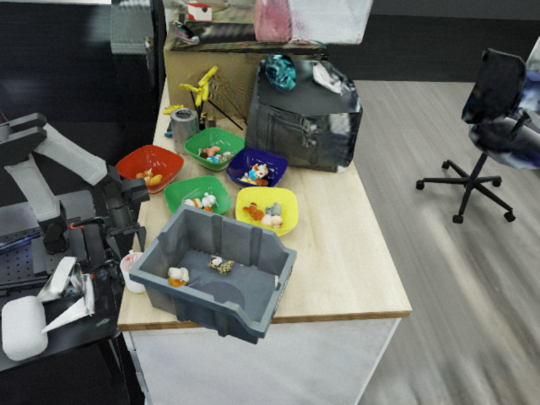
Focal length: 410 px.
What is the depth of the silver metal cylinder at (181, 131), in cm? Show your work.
Real size ≈ 10.1 cm
Edges: (172, 132), (198, 130)
Apparent size = sqrt((198 - 172)^2 + (132 - 130)^2) = 26 px
Distance = focal length * real size / apparent size = 410 * 10.1 / 26 = 159.3 cm
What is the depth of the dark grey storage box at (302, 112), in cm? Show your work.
Real size ≈ 39.2 cm
Edges: (250, 104), (360, 122)
Apparent size = sqrt((360 - 250)^2 + (122 - 104)^2) = 111 px
Distance = focal length * real size / apparent size = 410 * 39.2 / 111 = 144.8 cm
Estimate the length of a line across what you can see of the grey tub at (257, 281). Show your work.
Real size ≈ 36.3 cm
Edges: (147, 246), (281, 296)
Apparent size = sqrt((281 - 147)^2 + (296 - 246)^2) = 143 px
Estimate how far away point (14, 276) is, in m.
1.18
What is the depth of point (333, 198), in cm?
150.0
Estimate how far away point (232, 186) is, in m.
1.51
